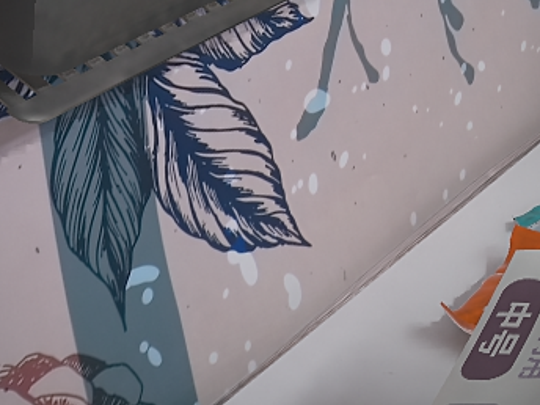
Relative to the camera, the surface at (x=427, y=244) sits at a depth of 104.0 centimetres.
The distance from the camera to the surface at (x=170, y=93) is 81.2 centimetres.
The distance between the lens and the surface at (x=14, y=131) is 71.7 centimetres.
